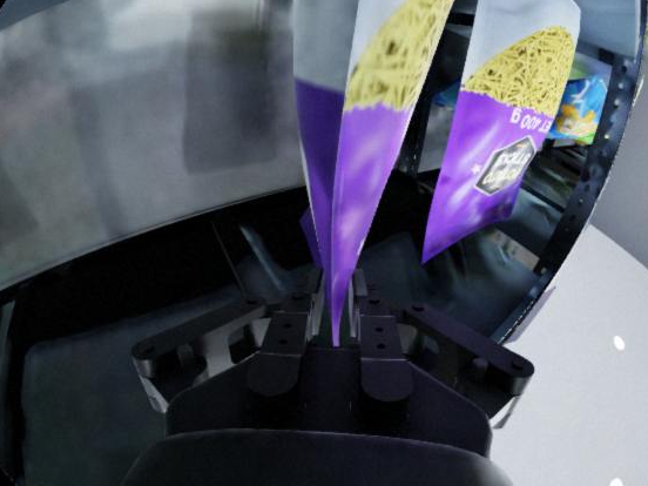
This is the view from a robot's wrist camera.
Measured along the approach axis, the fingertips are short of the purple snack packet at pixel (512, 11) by 34 mm.
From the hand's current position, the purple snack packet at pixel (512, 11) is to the right.
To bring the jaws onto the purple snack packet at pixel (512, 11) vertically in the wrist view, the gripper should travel 200 mm up.
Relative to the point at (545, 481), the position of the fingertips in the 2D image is higher.
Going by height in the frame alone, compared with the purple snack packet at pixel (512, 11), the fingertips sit lower.
